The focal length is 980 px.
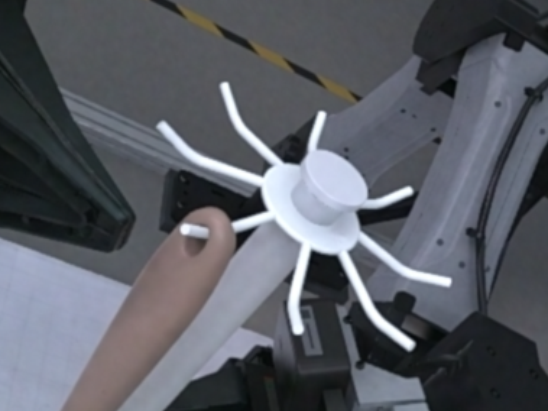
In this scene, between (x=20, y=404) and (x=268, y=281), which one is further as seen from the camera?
(x=20, y=404)

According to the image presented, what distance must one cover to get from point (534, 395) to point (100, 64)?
1.856 meters

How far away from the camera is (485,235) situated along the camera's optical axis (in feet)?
1.843

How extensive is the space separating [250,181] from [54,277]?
53.0 centimetres

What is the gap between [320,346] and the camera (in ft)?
1.335

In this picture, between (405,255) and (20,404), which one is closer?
(405,255)

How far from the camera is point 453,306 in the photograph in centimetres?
55.8

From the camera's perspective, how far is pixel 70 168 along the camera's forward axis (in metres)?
0.281

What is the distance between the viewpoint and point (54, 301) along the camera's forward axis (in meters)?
0.807

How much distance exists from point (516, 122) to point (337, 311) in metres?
0.214

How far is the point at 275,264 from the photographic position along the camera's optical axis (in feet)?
1.120

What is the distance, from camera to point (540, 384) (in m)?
0.469

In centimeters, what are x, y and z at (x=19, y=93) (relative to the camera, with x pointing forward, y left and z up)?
(28.1, 7.2, 3.2)

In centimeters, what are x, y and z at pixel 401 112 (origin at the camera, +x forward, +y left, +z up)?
(74.2, -9.6, 7.0)

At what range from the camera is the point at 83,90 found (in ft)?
6.900

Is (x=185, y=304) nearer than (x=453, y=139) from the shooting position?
Yes

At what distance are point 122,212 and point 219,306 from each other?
8.5 centimetres
